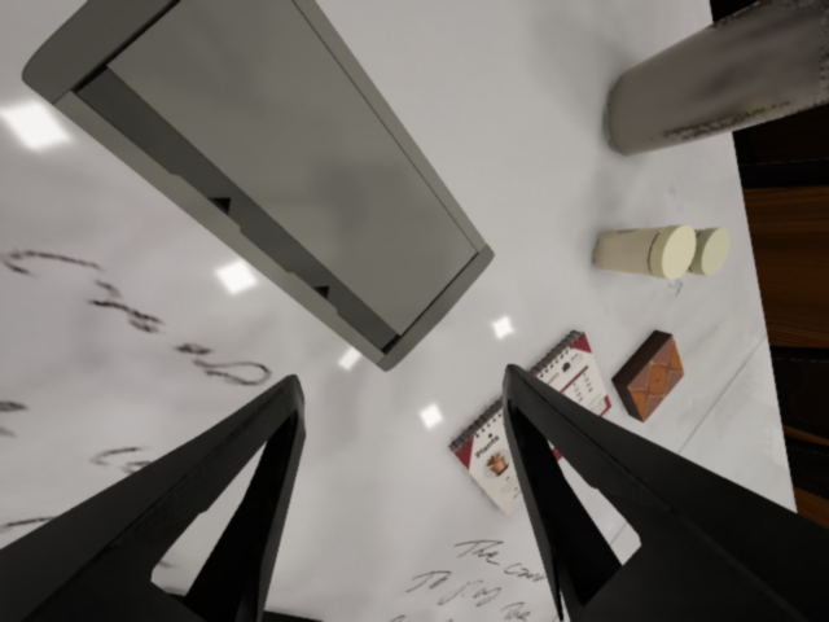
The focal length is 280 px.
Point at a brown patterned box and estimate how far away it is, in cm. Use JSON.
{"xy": [656, 364], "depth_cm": 38.9}
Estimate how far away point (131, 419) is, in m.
0.192
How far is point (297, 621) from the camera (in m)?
0.282
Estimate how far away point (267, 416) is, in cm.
7.4
